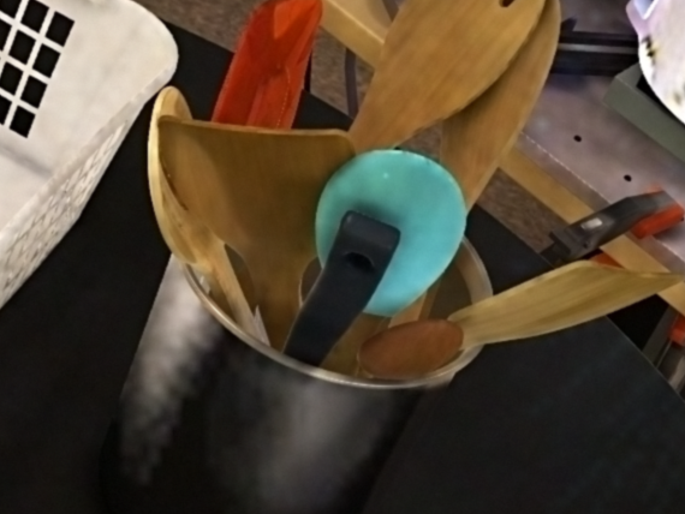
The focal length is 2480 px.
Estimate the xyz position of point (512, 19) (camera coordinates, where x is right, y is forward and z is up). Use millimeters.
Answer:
(73, 1068, 102)

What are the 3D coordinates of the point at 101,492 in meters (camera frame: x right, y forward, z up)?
(-0.112, 1.150, -0.110)

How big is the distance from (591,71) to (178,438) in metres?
0.568

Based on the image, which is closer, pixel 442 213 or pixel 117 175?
pixel 442 213

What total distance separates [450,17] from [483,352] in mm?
284

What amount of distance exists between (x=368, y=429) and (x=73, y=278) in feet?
0.819

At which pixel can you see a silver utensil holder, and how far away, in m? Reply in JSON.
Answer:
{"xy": [191, 500], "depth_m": 1.096}

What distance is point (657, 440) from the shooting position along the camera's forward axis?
1314 mm

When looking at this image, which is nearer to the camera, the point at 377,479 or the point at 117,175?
the point at 377,479

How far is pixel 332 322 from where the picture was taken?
99.8cm

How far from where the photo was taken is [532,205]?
2.720 metres

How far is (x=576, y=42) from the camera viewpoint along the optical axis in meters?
1.560

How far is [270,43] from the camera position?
106.8 centimetres

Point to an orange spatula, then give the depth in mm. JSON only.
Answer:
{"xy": [279, 53], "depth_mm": 1076}

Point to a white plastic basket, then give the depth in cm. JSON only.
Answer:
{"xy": [4, 219], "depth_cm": 126.3}

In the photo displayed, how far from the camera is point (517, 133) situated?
1.074 meters

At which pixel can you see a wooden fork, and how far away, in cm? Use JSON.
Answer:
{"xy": [441, 53], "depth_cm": 108.5}

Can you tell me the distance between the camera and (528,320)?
101.6 cm

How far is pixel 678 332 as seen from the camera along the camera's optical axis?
1.466 metres

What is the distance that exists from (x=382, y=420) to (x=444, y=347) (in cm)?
6.6

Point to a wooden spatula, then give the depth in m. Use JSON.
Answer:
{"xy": [269, 183], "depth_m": 0.961}

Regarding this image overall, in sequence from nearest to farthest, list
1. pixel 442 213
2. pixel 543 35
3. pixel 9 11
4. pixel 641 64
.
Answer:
pixel 442 213 → pixel 543 35 → pixel 9 11 → pixel 641 64
